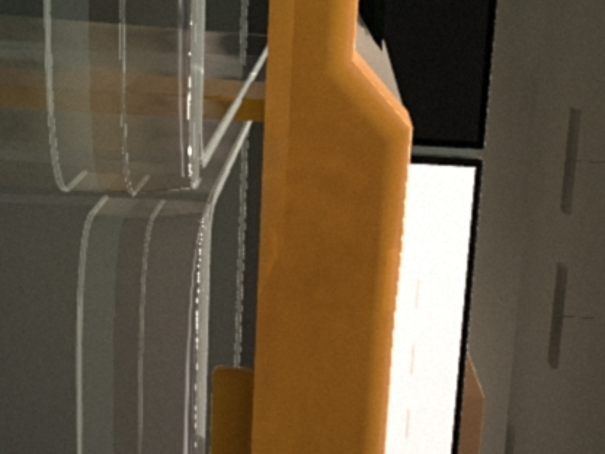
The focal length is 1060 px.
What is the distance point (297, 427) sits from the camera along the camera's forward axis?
153 millimetres

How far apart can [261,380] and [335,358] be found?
0.038ft

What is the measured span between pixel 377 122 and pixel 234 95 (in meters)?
0.023

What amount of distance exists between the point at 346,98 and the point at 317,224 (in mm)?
17

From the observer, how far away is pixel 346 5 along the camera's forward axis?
13.4 centimetres

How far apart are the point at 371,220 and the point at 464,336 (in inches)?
62.80

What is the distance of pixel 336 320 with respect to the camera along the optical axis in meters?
0.148

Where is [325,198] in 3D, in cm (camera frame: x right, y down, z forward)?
(0.3, -0.4, 14.0)

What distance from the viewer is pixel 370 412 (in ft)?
0.498

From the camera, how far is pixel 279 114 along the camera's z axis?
0.455ft

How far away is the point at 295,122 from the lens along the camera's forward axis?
0.137m

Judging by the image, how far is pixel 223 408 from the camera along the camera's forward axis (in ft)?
0.544

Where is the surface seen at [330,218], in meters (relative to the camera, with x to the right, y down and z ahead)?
(0.004, -0.001, 0.140)

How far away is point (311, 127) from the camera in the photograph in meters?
0.137

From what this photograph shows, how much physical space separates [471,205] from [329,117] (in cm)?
154.7

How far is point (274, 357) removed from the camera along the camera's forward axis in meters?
0.150

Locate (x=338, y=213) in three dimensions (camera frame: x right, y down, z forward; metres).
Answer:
(0.005, -0.002, 0.140)
